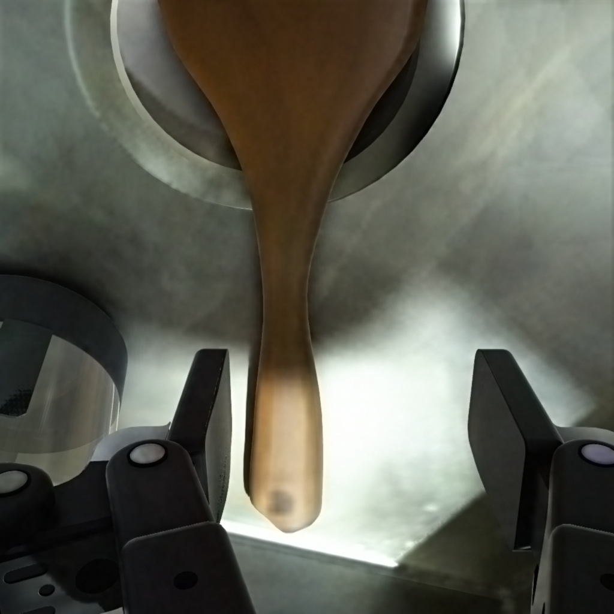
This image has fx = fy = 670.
| the brown wooden spatula located at (x=295, y=57) / the point at (x=27, y=191) distance | 0.095 meters. |
| greater camera distance (the point at (x=183, y=237), the brown wooden spatula located at (x=295, y=57)) | The point at (x=183, y=237). |
| camera depth of the point at (x=529, y=63) | 0.185 meters. |
